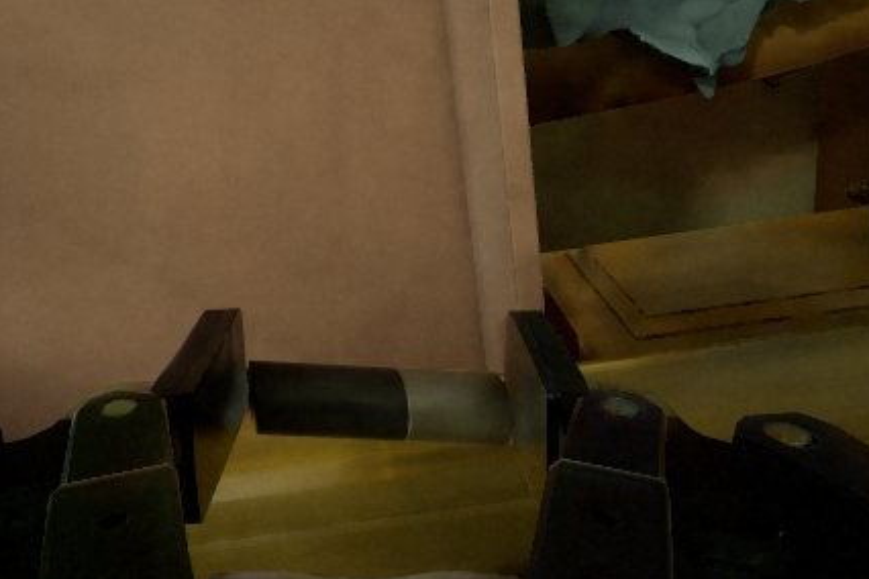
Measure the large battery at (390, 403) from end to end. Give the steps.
True span ~ 4.7 cm
Edges: (249, 397), (511, 409)
Apparent span = sqrt((511 - 249)**2 + (409 - 397)**2) = 262 px
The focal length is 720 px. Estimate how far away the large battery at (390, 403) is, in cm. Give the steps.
Distance = focal length * true span / apparent span = 720 * 4.7 / 262 = 12.9 cm
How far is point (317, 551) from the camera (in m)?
0.20
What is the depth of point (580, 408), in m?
0.09
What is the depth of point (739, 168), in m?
0.98
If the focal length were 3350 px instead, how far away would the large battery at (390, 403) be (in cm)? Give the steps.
Distance = focal length * true span / apparent span = 3350 * 4.7 / 262 = 60.1 cm
